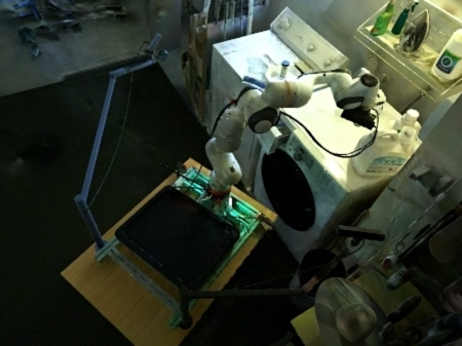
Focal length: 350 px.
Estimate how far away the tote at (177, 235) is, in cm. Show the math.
True size ≈ 37.6 cm
Endpoints: (151, 268), (203, 205)
Apparent size = √((203 − 151)² + (268 − 205)²) = 82 px
Distance from the camera = focal length × true size / apparent size = 350 × 37.6 / 82 = 160.5 cm
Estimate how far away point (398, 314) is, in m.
1.275
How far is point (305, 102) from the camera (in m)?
1.381
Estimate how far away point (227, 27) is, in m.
3.022
